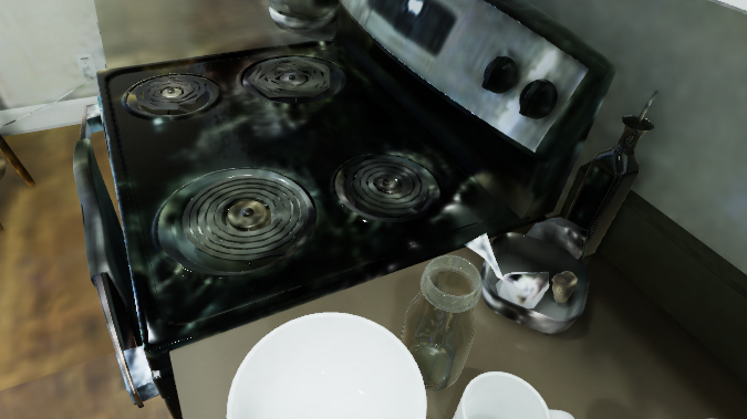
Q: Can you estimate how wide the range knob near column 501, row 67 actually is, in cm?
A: 4.7 centimetres
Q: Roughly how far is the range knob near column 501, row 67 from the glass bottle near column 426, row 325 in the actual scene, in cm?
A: 40.9 centimetres
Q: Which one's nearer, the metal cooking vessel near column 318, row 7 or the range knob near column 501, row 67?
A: the range knob
